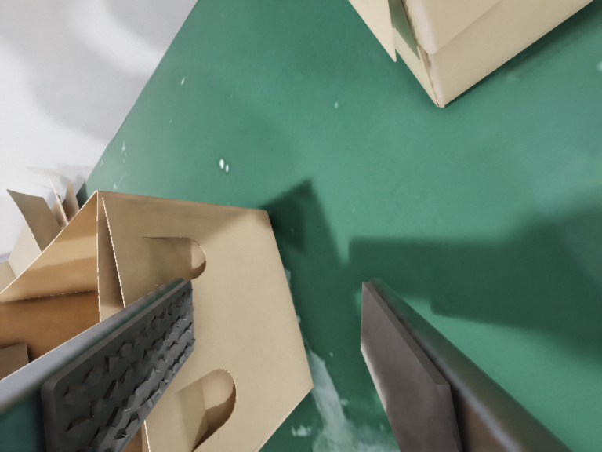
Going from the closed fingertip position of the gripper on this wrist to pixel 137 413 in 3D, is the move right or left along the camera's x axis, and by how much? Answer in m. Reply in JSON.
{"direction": "left", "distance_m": 0.029}

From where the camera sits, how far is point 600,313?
0.09m

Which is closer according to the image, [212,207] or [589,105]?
[589,105]

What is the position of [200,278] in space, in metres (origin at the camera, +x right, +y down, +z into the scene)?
(-0.044, 0.023, 0.113)

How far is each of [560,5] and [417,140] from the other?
5.6 centimetres

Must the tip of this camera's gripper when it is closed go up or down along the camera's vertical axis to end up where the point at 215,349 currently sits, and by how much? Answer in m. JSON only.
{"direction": "down", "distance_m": 0.020}

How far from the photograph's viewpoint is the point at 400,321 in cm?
6.0

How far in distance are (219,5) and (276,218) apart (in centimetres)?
17.8

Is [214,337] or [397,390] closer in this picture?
[397,390]

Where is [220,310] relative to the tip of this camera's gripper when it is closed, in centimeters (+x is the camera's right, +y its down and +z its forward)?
(-2.8, 0.7, 2.6)

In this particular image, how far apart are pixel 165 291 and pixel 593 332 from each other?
14.0cm

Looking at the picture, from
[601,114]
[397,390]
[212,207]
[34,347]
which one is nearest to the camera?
[397,390]

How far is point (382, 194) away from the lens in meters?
0.13

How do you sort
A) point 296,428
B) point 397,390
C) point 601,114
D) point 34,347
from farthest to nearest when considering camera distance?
1. point 34,347
2. point 296,428
3. point 601,114
4. point 397,390

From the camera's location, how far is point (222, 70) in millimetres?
200

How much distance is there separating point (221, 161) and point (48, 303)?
220mm

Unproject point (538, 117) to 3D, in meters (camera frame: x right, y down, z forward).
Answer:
(0.088, -0.040, 0.097)

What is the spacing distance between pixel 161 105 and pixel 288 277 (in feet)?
0.70

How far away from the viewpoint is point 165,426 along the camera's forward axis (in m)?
0.08

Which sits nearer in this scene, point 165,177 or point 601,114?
point 601,114

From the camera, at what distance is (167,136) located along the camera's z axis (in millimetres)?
243

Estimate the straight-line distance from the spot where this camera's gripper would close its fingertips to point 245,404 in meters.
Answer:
0.05

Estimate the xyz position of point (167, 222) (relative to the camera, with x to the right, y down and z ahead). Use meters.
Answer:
(-0.057, -0.002, 0.111)

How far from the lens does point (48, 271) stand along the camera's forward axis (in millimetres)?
163

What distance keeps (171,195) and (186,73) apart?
0.11m

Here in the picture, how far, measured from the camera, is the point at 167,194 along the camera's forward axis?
0.788 feet

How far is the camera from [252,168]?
0.18m
